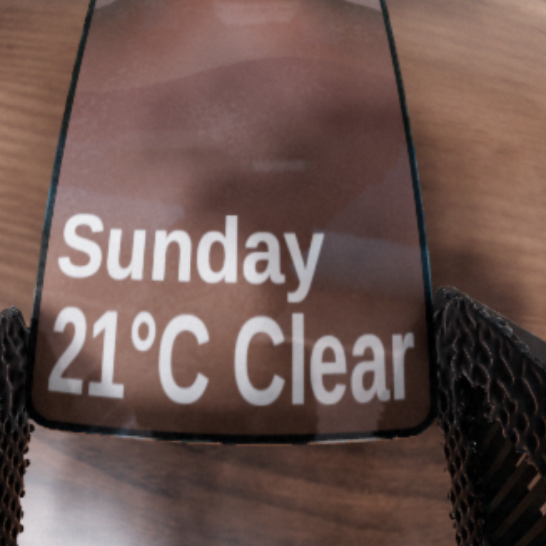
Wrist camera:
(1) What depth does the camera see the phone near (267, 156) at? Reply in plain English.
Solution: The depth is 0.10 m.
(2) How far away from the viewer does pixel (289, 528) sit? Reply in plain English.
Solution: Maybe 0.12 m.
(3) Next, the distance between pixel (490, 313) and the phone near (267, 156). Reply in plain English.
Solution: The distance is about 0.05 m.
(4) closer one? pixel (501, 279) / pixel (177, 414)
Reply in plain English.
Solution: It looks like pixel (177, 414) is nearer.
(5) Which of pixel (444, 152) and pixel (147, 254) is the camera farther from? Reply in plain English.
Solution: It would be pixel (444, 152).
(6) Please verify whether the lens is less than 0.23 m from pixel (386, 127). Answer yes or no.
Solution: Yes
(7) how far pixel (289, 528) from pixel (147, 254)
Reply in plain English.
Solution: Roughly 0.08 m.
